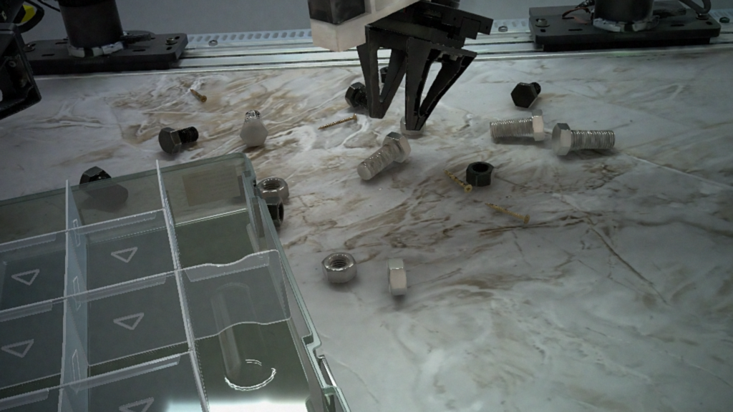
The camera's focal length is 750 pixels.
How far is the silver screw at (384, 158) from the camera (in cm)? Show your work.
True size ≈ 5.1 cm
Edge pixels: (364, 179), (405, 138)
Apparent size = sqrt((405 - 364)^2 + (179 - 138)^2) = 58 px
Depth = focal length * true size / apparent size = 750 * 5.1 / 58 = 65.9 cm
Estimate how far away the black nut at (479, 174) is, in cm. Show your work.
True size ≈ 2.3 cm
Edge pixels: (466, 174), (494, 174)
Apparent size = 494 - 466 = 28 px
Depth = focal length * true size / apparent size = 750 * 2.3 / 28 = 61.6 cm
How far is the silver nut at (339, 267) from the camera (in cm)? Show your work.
True size ≈ 2.4 cm
Edge pixels: (322, 267), (357, 267)
Apparent size = 357 - 322 = 35 px
Depth = focal length * true size / apparent size = 750 * 2.4 / 35 = 51.4 cm
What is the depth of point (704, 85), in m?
0.737
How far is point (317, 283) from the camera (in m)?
0.514
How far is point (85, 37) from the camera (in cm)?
86.0
